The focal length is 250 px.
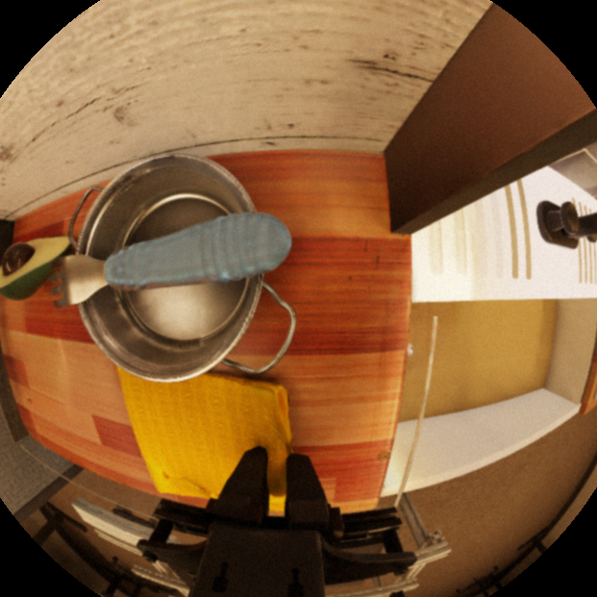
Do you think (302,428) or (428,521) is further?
(428,521)

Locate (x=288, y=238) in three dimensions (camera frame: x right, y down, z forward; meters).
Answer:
(-0.003, -0.019, 0.076)

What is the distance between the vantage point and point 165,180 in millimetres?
98

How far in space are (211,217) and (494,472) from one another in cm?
151.8

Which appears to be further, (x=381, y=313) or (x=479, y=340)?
(x=479, y=340)

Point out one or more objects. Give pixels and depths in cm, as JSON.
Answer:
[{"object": "blue handled fork", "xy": [181, 262], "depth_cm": 8.1}]

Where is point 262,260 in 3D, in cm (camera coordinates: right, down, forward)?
(-1.1, -1.2, 7.4)

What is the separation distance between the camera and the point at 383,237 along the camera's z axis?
0.12 m

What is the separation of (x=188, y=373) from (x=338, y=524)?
0.274 feet

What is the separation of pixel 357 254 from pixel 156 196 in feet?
0.36

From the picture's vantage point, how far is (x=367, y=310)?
4.75 inches

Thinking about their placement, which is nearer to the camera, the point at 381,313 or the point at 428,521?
the point at 381,313

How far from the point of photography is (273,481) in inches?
3.66

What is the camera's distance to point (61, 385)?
0.12 meters

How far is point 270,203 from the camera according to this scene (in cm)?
11.6

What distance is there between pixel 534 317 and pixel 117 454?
473 mm

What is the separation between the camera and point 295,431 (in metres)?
0.13

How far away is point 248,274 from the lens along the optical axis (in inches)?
3.05
